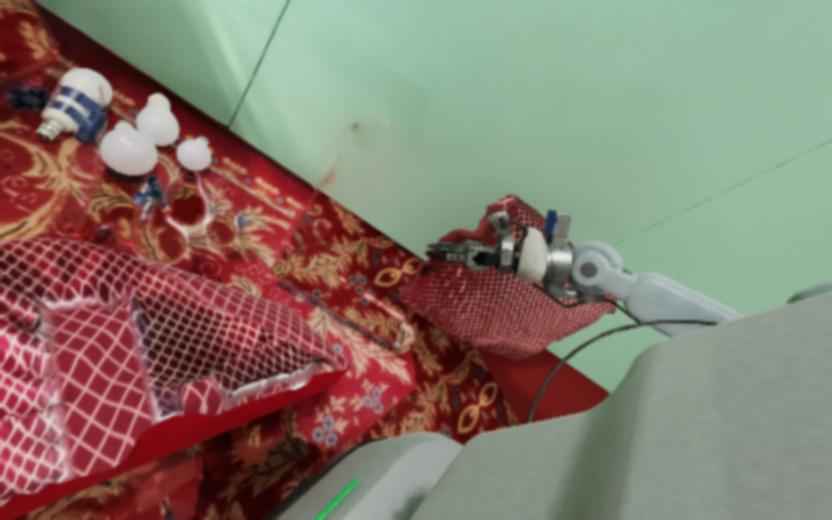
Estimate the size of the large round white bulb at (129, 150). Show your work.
Real span ≈ 7.7 cm
Endpoints: (112, 168), (144, 135)
Apparent span = sqrt((144 - 112)^2 + (168 - 135)^2) = 46 px
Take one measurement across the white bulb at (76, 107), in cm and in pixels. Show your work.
Real span ≈ 11.7 cm
Endpoints: (70, 131), (88, 70)
Apparent span = sqrt((88 - 70)^2 + (131 - 70)^2) = 64 px
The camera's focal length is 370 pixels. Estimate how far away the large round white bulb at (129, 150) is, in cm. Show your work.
Distance from the camera = focal length * real span / apparent span = 370 * 7.7 / 46 = 61.9 cm
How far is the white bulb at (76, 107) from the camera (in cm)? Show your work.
Distance from the camera = focal length * real span / apparent span = 370 * 11.7 / 64 = 67.6 cm
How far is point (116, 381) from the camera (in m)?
0.425
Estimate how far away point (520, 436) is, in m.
0.287
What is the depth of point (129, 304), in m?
0.485
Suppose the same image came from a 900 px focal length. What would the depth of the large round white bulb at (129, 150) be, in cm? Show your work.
Distance from the camera = focal length * real span / apparent span = 900 * 7.7 / 46 = 150.7 cm
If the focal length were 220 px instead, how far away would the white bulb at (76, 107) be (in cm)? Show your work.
Distance from the camera = focal length * real span / apparent span = 220 * 11.7 / 64 = 40.2 cm
